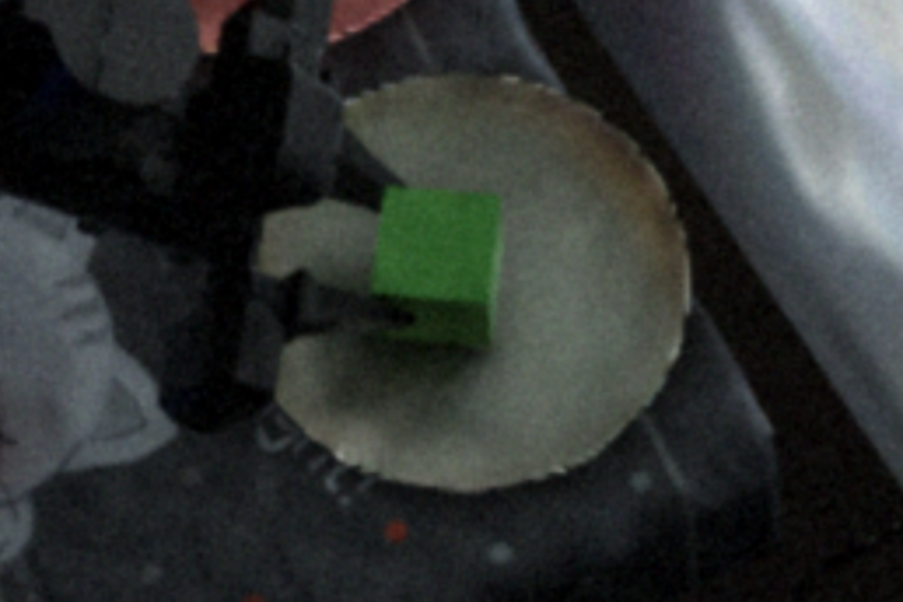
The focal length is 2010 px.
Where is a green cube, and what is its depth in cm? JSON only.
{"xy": [453, 267], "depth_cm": 83.8}
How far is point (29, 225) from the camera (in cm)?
92.6
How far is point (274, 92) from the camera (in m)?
0.758
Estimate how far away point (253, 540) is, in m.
0.872
